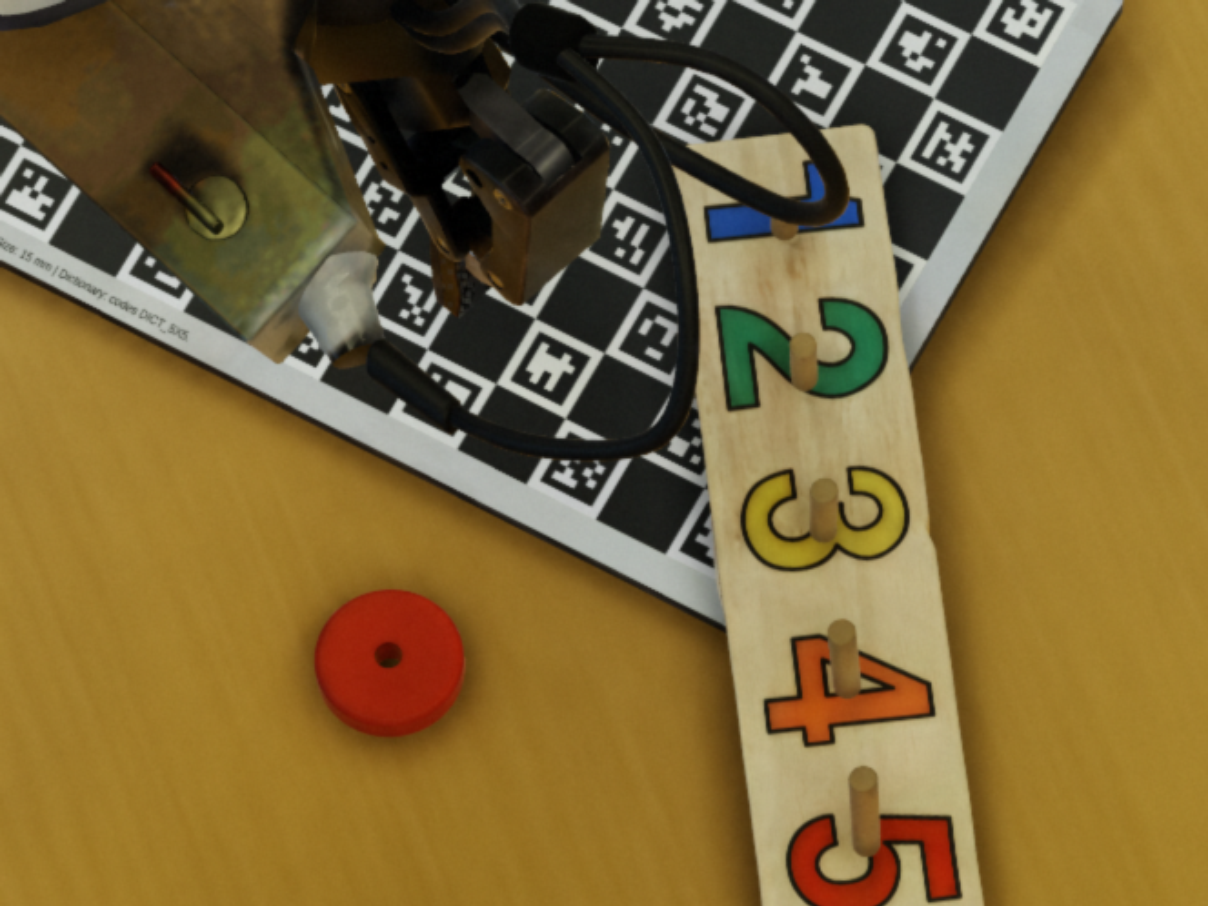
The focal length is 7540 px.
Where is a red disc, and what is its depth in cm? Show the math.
Position in the image: (373, 626)
Edge pixels: (315, 663), (465, 663)
Apparent size = 465 - 315 = 150 px
True size: about 3.7 cm
Distance = focal length * true size / apparent size = 7540 * 3.7 / 150 = 186.0 cm
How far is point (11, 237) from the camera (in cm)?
191.4
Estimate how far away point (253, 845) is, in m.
1.856
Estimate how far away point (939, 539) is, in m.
1.890
